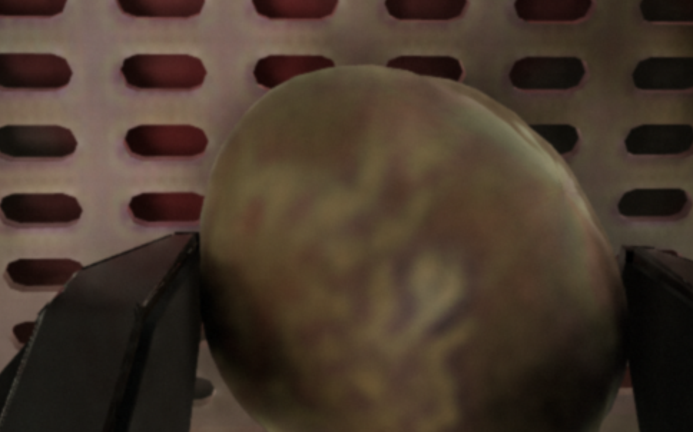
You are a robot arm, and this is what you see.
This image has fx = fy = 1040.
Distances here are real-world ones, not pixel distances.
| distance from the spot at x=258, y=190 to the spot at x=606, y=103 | 5.9 cm |
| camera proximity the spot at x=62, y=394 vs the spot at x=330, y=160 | the spot at x=62, y=394 |
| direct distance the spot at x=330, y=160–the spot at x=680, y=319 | 3.3 cm |
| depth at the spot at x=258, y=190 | 9.3 cm |
